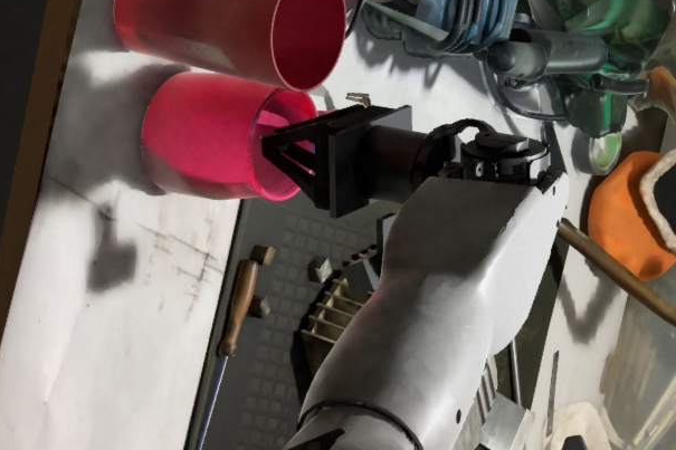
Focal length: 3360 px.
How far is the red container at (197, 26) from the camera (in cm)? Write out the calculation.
Real size ≈ 18.1 cm
Edges: (114, 17), (346, 31)
Apparent size = √((346 - 114)² + (31 - 17)²) = 232 px
Distance = focal length · real size / apparent size = 3360 · 18.1 / 232 = 262.1 cm
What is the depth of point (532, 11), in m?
3.049
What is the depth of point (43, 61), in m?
2.585
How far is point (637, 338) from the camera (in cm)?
329.5
